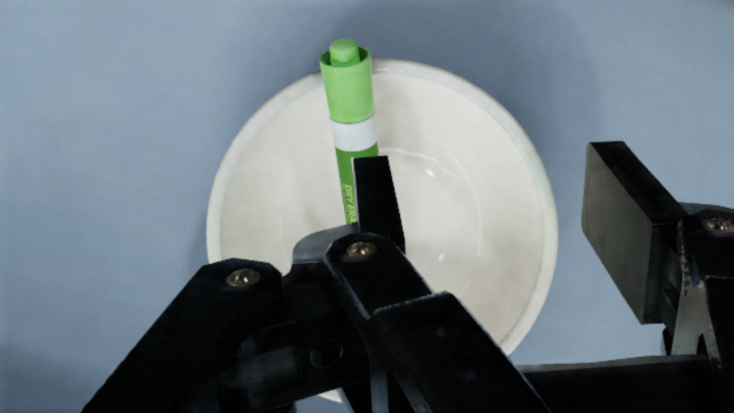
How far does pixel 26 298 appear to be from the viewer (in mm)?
358

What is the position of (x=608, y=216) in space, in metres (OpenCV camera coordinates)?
(0.047, 0.002, 0.157)

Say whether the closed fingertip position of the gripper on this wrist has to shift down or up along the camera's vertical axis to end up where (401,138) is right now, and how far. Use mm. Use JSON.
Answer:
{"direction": "up", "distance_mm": 25}

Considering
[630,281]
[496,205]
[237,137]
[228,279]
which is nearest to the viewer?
[228,279]

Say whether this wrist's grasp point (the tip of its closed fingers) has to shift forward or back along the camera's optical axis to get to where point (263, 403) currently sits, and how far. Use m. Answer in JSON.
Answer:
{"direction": "back", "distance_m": 0.051}

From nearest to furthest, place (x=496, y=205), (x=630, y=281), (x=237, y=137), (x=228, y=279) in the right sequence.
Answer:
(x=228, y=279)
(x=630, y=281)
(x=237, y=137)
(x=496, y=205)

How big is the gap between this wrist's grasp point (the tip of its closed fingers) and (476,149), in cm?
15.8

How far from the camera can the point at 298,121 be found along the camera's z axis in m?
0.32

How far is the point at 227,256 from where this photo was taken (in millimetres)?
306

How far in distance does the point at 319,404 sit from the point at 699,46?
232 mm

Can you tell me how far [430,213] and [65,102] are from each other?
0.544 ft

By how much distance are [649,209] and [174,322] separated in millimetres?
82

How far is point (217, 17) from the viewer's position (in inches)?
13.55

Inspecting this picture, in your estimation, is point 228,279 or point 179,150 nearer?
point 228,279

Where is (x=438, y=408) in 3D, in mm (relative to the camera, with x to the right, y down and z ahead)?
(8, 22, 86)

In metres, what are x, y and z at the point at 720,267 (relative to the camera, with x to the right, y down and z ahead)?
(0.051, 0.009, 0.115)

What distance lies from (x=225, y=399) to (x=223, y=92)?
24.1 cm

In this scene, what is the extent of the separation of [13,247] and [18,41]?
90 mm

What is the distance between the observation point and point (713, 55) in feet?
1.14

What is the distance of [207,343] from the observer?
105 millimetres

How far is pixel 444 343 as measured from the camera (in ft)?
0.31

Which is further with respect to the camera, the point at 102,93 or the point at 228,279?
the point at 102,93

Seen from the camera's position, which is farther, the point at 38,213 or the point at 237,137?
the point at 38,213

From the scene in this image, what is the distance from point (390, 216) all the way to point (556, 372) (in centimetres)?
4.8

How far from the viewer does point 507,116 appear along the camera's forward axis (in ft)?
0.95

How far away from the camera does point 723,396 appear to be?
0.09 meters

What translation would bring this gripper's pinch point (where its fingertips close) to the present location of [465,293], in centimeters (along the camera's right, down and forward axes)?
(1.6, 4.1, 16.6)
